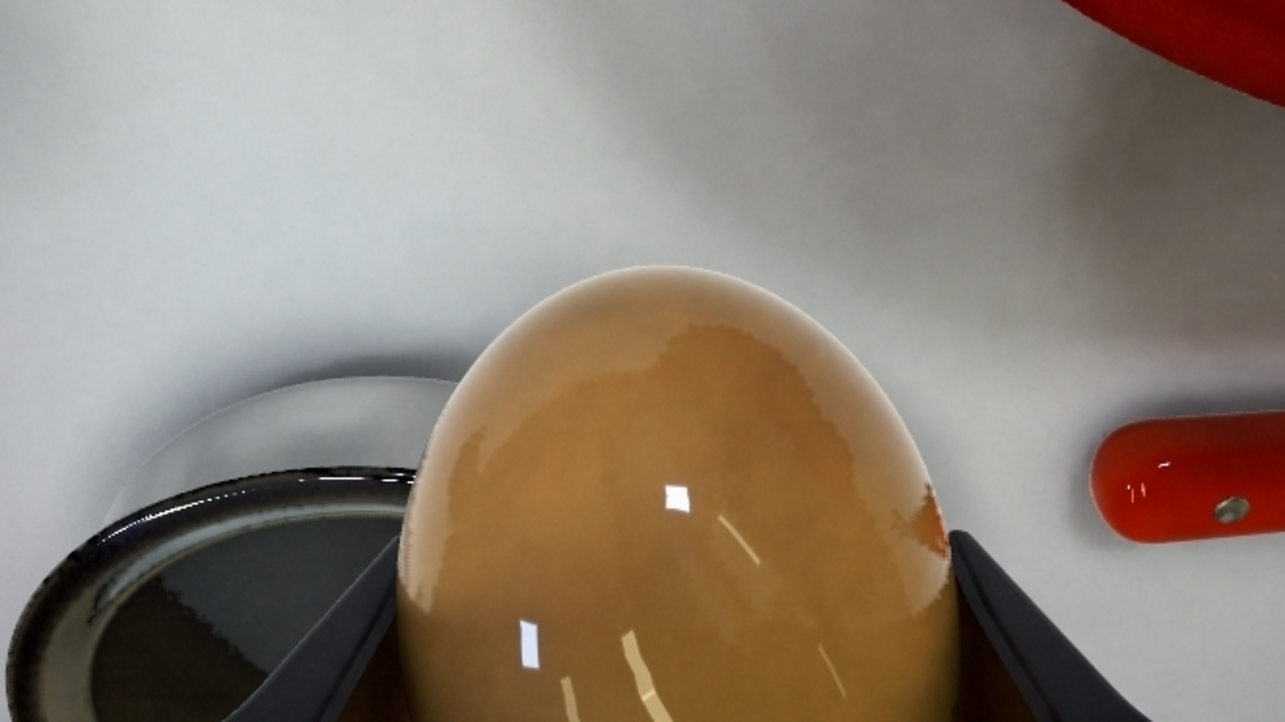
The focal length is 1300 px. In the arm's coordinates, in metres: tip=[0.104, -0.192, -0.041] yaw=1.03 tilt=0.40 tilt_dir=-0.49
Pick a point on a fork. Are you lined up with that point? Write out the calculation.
Fork: at (1260, 455)
Spot straight below the gripper: (686, 479)
Gap right in the image ≈ 0.077 m
Gap up in the image ≈ -0.032 m
Image right, in the arm's axes = (cos(yaw), sin(yaw)) = (cos(1.03), sin(1.03)) = (0.515, 0.857)
Image up, in the arm's axes = (-sin(yaw), cos(yaw)) = (-0.857, 0.515)
Move = gap right × image right + gap up × image up = 0.077 × (0.515, 0.857) + (-0.032) × (-0.857, 0.515) = (0.067, 0.050) m
Target = tip + move = (0.104, -0.192) + (0.067, 0.050) = (0.171, -0.142) m
Length of the move = √(0.067² + 0.050²) = 0.084 m
Lined up (within 0.02 m)? 0.084 ≥ 0.02, so no
